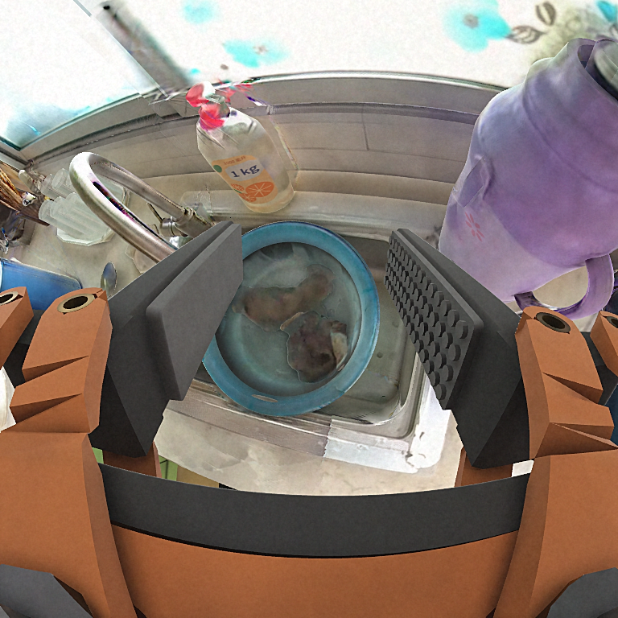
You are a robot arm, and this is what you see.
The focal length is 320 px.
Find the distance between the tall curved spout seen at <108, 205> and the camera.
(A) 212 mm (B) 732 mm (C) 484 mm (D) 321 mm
A

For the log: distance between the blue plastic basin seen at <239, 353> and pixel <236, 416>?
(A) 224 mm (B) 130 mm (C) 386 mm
B

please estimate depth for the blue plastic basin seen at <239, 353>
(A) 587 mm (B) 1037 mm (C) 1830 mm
A

